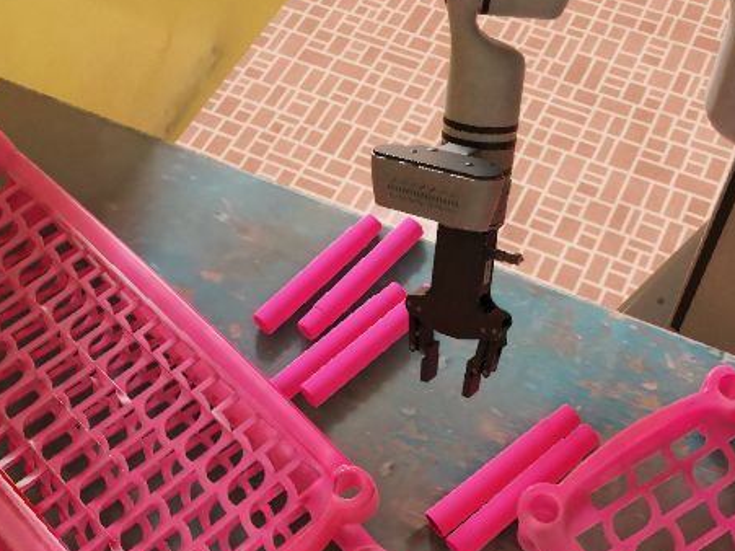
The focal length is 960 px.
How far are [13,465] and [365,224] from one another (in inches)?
16.30

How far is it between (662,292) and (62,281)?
91.7cm

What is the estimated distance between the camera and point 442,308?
781mm

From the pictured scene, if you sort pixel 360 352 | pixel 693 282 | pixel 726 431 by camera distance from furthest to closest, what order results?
1. pixel 693 282
2. pixel 360 352
3. pixel 726 431

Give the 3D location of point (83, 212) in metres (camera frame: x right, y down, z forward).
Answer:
(-0.295, -0.065, 1.002)

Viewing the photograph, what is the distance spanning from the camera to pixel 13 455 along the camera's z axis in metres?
0.840

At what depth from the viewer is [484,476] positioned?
33.29 inches

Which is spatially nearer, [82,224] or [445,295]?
[445,295]

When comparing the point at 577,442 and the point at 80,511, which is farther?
the point at 577,442

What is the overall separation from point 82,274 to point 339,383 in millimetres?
306

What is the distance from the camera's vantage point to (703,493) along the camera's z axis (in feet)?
2.608

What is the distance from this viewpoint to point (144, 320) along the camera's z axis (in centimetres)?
97.0

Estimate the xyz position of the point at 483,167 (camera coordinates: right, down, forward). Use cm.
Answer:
(7.9, -7.4, 64.9)

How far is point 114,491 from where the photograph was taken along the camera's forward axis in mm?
817

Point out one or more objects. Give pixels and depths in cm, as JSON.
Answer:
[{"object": "pink tube leg", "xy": [287, 294], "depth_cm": 96.3}, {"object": "pink grid shelf", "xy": [33, 528], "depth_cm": 79.5}]

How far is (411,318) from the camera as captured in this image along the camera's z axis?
0.807 meters

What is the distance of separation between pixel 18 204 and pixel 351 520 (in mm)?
523

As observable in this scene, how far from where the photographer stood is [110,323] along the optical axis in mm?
929
